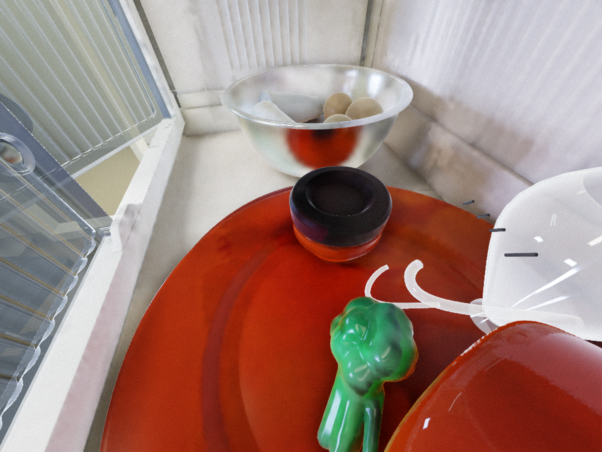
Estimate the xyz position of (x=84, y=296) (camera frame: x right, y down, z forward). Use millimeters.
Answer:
(-113, 37, 115)

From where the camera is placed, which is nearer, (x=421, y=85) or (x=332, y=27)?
(x=421, y=85)

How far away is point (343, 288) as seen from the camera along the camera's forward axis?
0.15m

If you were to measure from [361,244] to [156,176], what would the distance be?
0.602 ft

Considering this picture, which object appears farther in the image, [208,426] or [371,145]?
[371,145]

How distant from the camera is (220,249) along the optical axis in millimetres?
160

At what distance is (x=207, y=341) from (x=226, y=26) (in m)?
0.33

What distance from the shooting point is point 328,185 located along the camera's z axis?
0.515 feet

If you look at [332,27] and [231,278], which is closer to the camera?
[231,278]

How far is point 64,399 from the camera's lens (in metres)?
0.09

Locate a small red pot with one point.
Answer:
(345, 254)

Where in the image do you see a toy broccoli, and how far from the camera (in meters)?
(365,358), 0.080 meters

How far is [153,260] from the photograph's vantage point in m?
0.18

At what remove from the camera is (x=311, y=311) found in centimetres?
13.9

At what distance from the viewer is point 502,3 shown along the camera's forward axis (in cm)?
14.2

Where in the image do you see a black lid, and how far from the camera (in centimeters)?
(344, 205), 14.2 centimeters

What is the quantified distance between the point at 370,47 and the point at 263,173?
0.23 m

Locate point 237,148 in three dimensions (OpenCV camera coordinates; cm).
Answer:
(-8.5, -10.3, 29.4)

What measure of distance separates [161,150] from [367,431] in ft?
0.85

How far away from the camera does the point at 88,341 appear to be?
101 mm
